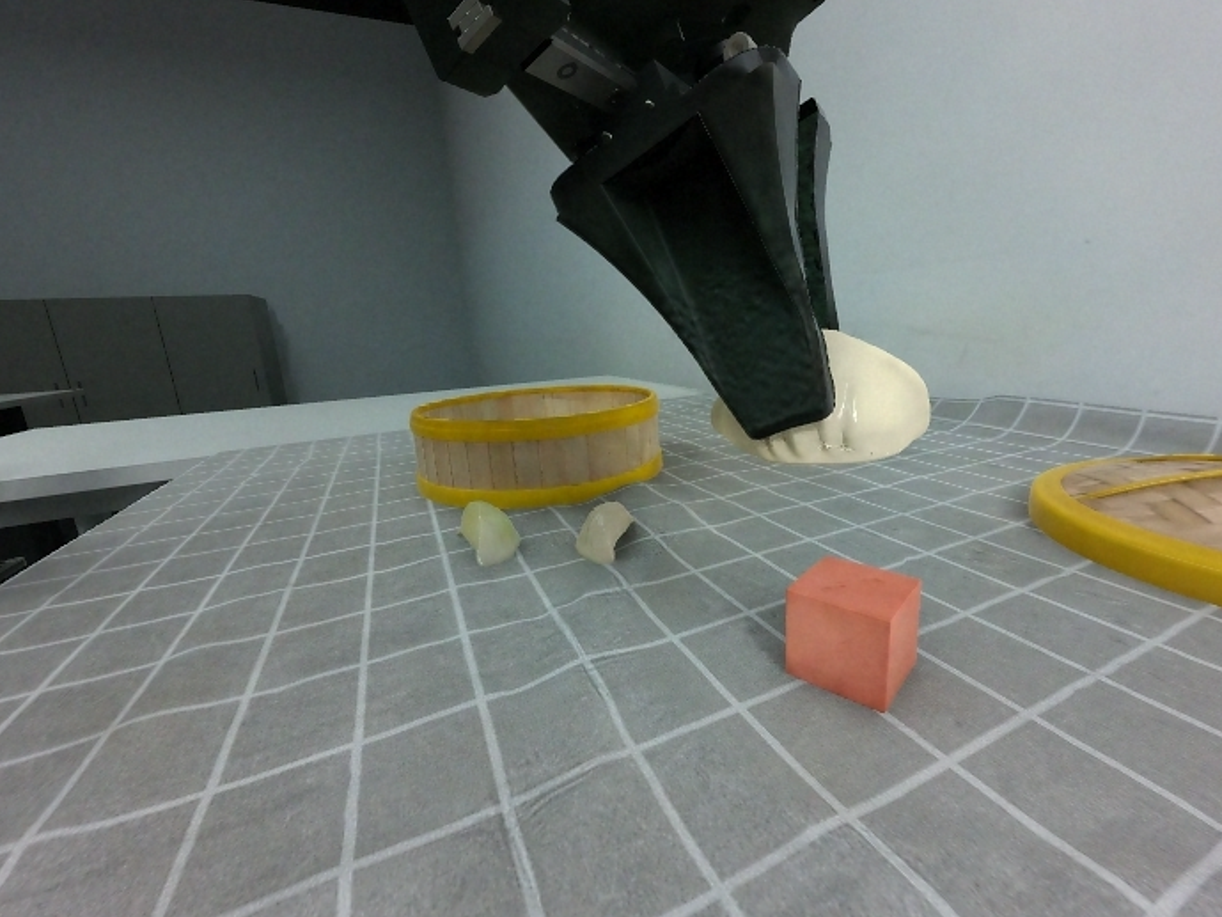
Looking at the picture, what's the actual width of the orange cube block at (x=838, y=628)? (Unit: centimetres)
4.8 centimetres
Is it the orange cube block at (x=838, y=628) or the bamboo steamer at (x=545, y=442) that's closer to the camera?
the orange cube block
What's the distance from my viewpoint to the dumpling at (x=593, y=540)? (Unit: centimetres)
30.0 centimetres
